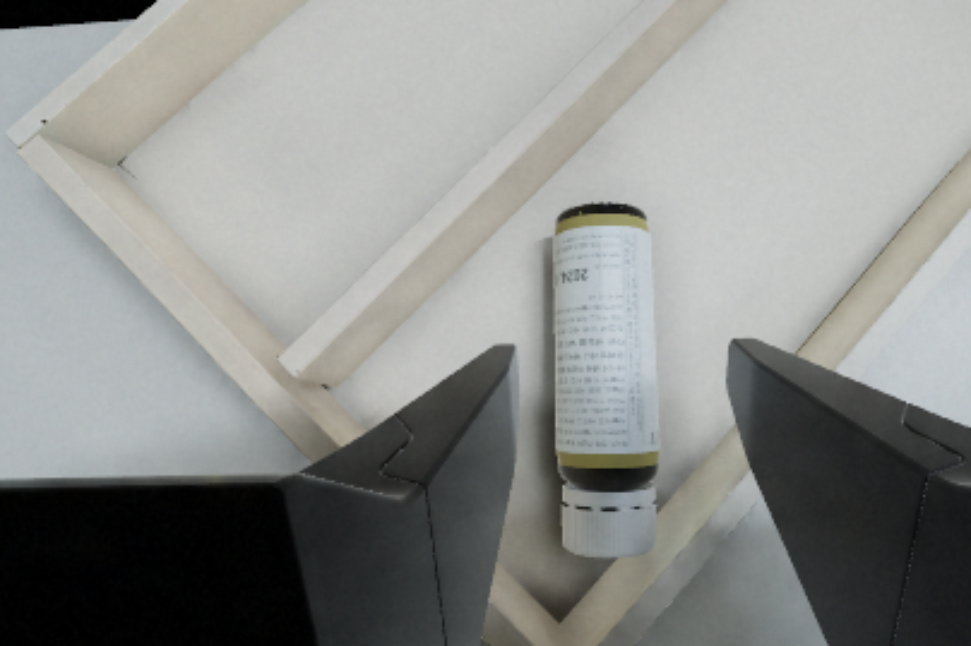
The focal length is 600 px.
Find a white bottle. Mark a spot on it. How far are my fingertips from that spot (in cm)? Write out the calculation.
Where the fingertips would meet: pixel (622, 370), depth: about 11.0 cm
White bottle: pixel (611, 258), depth: about 13.6 cm
Ahead = object depth - fingertip depth = 13.6 - 11.0 = 2.6 cm
Right of the fingertips: about 0.1 cm
Down from the fingertips: about -2.1 cm
Total distance = sqrt(ahead^2 + right^2 + down^2) = sqrt(2.6^2 + 0.1^2 + (-2.1)^2) = 3.3 cm
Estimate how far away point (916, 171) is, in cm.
16.8
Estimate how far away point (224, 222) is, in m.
0.163
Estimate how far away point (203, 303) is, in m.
0.132
